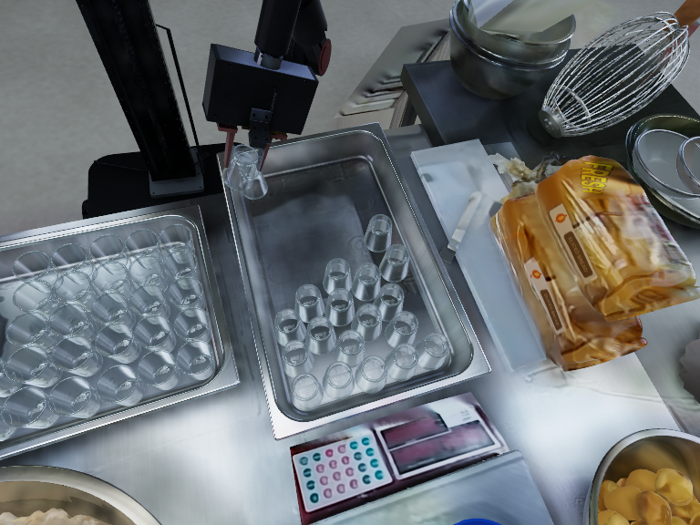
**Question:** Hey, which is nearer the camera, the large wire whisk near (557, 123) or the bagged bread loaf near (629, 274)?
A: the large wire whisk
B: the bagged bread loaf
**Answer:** B

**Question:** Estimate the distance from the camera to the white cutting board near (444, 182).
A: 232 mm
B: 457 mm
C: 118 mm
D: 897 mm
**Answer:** D

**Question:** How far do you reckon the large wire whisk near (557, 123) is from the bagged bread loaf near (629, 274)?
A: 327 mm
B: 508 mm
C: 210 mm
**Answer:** B

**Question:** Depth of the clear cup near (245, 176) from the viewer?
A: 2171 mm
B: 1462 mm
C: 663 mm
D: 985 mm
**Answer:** C

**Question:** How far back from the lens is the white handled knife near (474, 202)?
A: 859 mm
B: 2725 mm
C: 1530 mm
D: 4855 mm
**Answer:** A

